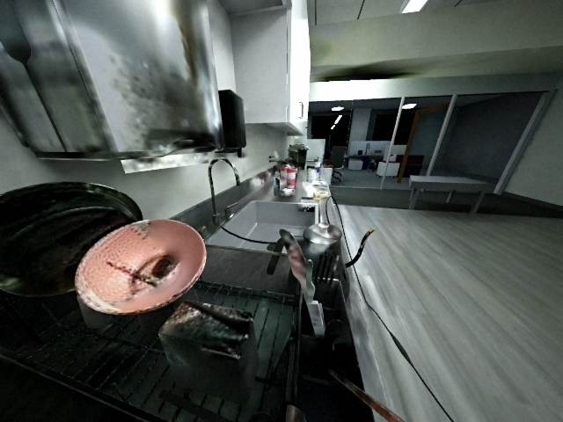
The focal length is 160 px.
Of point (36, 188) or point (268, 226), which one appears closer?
point (36, 188)

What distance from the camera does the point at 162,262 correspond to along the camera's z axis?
11.48 inches

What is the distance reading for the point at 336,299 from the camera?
238 mm

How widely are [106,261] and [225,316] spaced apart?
208 millimetres

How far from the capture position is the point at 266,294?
353 millimetres

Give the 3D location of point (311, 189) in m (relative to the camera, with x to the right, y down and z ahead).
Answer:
(0.244, -0.173, 1.312)

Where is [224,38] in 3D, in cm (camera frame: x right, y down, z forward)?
(-28.0, -85.2, 80.6)

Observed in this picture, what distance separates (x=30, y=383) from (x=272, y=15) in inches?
49.72

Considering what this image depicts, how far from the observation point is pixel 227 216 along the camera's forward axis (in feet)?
2.600

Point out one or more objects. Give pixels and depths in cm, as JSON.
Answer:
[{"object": "upturned tub", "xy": [207, 331], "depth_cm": 17.8}, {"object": "long thin utensil", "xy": [355, 389], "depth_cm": 9.5}, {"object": "pink bowl", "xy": [150, 279], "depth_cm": 26.8}]

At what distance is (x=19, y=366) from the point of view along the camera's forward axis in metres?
0.076

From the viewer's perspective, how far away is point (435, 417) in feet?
2.552

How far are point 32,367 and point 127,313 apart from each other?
14.9 centimetres

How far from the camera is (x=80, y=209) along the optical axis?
0.694ft

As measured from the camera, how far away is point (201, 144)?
390mm

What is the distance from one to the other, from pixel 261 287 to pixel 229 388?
231 mm

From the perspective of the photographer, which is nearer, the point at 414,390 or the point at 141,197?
the point at 141,197
